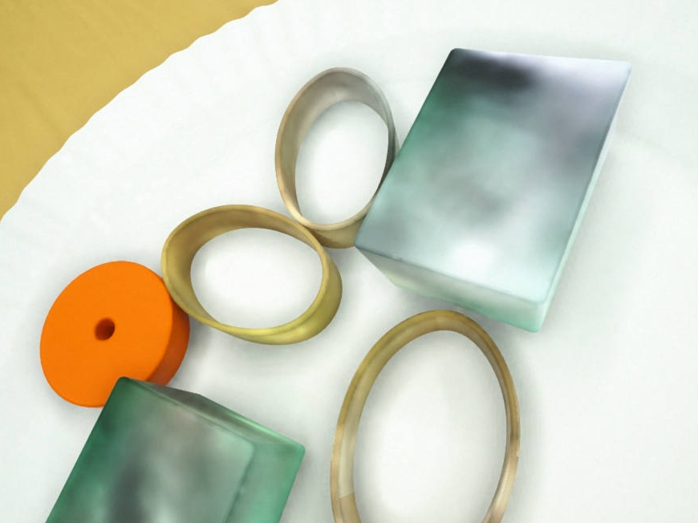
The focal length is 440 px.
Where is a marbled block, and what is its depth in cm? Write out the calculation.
Pixel: (521, 146)
Opposite edges: (440, 301), (534, 55)
Apparent size = √((534 − 440)² + (301 − 55)²) = 263 px
True size ≈ 4.7 cm
Depth = focal length × true size / apparent size = 440 × 4.7 / 263 = 7.9 cm
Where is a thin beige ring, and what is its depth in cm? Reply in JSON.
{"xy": [338, 477], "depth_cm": 7.7}
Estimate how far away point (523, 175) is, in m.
0.07
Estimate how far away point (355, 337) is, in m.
0.10
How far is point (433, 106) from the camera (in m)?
0.08
